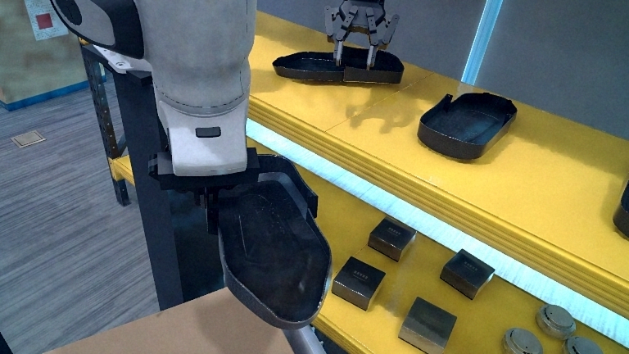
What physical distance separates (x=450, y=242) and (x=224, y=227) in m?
1.367

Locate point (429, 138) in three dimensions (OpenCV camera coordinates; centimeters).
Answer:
(21.7, -7.3, 79.6)

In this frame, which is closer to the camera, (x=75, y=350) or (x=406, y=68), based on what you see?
(x=75, y=350)

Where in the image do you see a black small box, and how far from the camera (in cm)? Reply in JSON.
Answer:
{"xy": [464, 280], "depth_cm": 119.7}

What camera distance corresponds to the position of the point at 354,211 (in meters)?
1.476

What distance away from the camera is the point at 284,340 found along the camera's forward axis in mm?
654

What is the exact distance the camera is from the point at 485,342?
110.1 cm

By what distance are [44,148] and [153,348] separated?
1.753 meters

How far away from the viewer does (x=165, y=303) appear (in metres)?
1.239

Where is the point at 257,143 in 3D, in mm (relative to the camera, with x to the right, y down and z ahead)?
(-239, -139, 1771)

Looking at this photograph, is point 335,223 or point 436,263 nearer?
point 436,263

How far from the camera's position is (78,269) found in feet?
4.742

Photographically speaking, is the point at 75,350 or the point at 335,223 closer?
the point at 75,350

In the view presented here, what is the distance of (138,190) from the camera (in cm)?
101.3

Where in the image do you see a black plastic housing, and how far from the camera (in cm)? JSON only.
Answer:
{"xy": [264, 217], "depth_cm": 58.8}

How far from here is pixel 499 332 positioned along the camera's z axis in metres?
1.133

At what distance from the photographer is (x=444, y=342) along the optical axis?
1025 mm

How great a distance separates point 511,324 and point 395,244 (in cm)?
37.5

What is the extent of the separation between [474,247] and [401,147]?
3.546 feet
